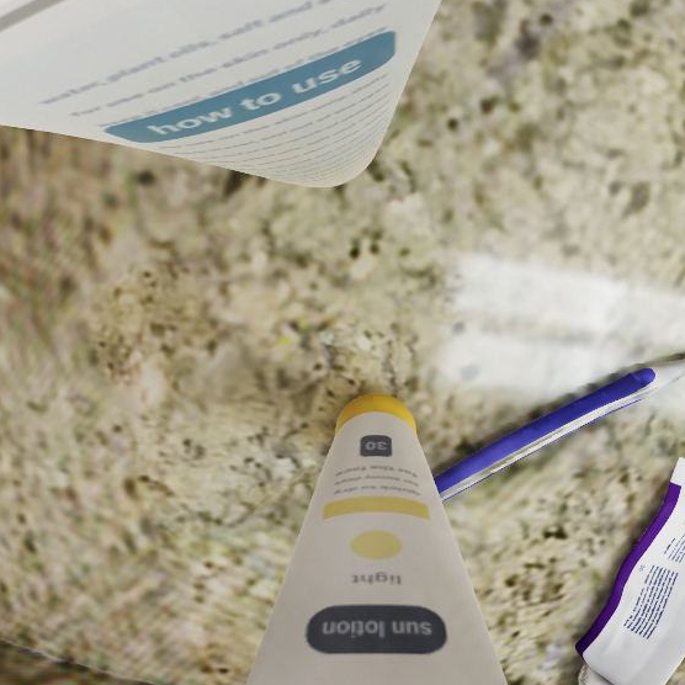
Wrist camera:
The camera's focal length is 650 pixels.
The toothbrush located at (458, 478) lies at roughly 9.6 in from the camera.
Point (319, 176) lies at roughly 6.3 in from the camera.
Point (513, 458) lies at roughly 9.5 in from the camera.
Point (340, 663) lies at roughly 4.8 in from the camera.
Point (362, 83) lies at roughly 3.5 in from the camera.
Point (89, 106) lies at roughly 2.6 in from the camera.
